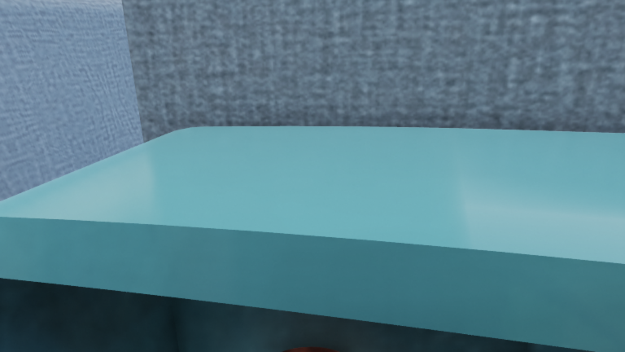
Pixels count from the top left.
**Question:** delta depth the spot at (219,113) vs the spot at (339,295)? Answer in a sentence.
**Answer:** With the spot at (339,295) set to zero depth, the spot at (219,113) sits at 4.2 inches.

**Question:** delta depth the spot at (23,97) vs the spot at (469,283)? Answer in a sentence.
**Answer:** With the spot at (469,283) set to zero depth, the spot at (23,97) sits at 7.2 inches.

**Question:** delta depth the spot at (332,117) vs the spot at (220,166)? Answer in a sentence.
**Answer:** With the spot at (220,166) set to zero depth, the spot at (332,117) sits at 2.4 inches.

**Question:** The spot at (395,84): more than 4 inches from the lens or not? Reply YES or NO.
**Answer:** YES

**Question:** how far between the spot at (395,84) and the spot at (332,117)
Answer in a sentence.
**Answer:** distance from the spot at (395,84) to the spot at (332,117) is roughly 1.0 inches

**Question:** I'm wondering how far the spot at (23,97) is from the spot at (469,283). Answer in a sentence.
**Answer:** Measured point to point, the spot at (469,283) and the spot at (23,97) are 10.4 inches apart.

